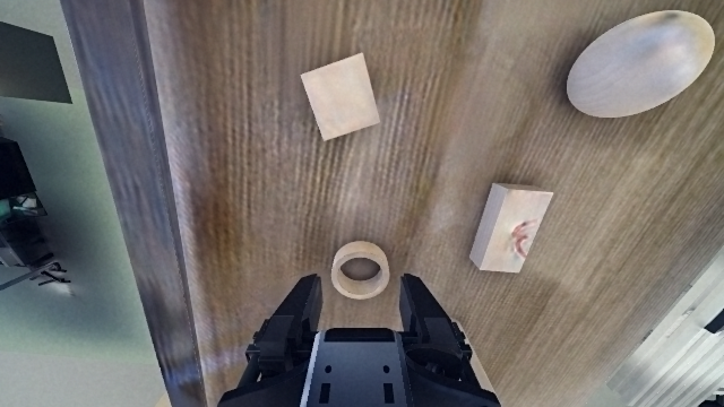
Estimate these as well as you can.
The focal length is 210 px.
Query: What distance is the flat wooden block near (x=510, y=243) from the camera at? Answer in inches. Leave out the unit.
Result: 5.5
Query: What distance is the cube near (x=339, y=86) from the camera at? Answer in inches. Leave out the unit.
Result: 3.7
Query: What distance is the ring near (x=348, y=287) from the camera at? Answer in inches. Leave out the unit.
Result: 6.2
Query: What distance is the wooden ball near (x=670, y=61) from the camera at? Answer in inches. Leave out the unit.
Result: 3.2
Query: What distance is the spot at (x=330, y=339) from the camera at? Answer in inches. Leave out the unit.
Result: 2.5
